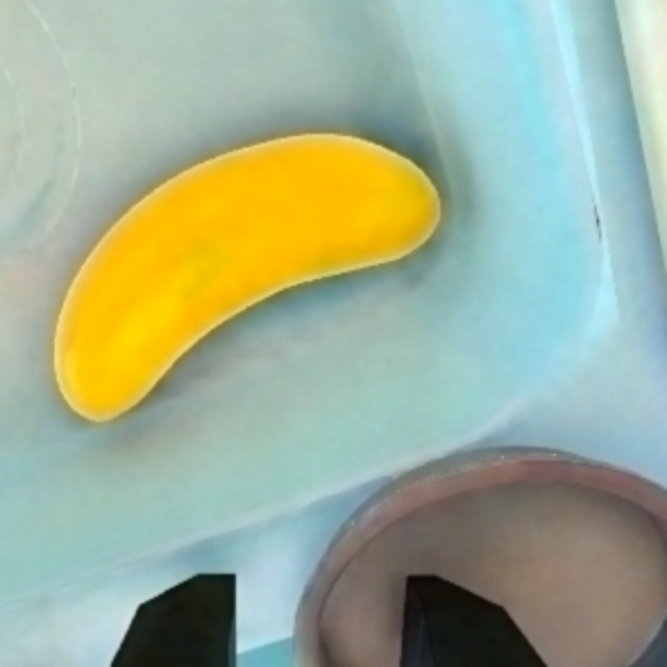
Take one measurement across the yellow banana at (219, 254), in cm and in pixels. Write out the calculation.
Physical span ≈ 7.6 cm
Opposite edges: (54, 347), (398, 155)
Span in the image = √((398 - 54)² + (347 - 155)²) = 394 px
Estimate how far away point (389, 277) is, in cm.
15.3
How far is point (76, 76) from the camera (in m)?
0.137
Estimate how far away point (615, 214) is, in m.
0.089
